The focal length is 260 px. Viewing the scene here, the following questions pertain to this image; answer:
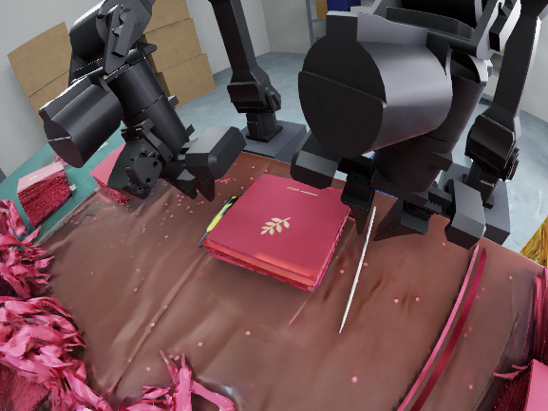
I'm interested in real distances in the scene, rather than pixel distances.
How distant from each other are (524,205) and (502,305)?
47.35 inches

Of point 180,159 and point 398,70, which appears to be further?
point 180,159

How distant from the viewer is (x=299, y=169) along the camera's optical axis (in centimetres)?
21.9

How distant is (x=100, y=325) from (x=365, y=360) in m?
0.362

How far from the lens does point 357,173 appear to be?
0.744ft

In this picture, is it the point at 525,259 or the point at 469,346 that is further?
the point at 525,259

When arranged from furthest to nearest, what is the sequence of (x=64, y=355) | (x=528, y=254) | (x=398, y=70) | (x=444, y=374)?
1. (x=528, y=254)
2. (x=64, y=355)
3. (x=444, y=374)
4. (x=398, y=70)

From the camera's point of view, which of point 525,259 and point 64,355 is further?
point 525,259

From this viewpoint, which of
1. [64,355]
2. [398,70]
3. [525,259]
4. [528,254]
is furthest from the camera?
[528,254]

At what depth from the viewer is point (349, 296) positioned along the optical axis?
0.960 feet

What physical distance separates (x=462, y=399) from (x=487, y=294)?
0.456 feet

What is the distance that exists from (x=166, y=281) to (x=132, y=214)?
0.604 ft

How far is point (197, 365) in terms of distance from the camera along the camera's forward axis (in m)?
0.256

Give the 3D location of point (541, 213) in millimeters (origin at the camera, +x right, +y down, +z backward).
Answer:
(1380, 24, -850)

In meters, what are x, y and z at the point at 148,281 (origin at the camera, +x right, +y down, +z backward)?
(-0.187, 0.112, -0.349)

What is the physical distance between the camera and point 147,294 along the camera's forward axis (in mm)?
333

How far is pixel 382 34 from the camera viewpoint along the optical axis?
0.286 feet

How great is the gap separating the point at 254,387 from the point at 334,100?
0.274m

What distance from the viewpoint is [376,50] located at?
8.4cm

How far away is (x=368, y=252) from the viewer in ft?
1.089

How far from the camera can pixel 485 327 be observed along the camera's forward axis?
219 millimetres

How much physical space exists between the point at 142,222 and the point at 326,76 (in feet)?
1.410

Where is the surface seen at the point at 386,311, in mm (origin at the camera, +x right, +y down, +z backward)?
(131, 123, -269)
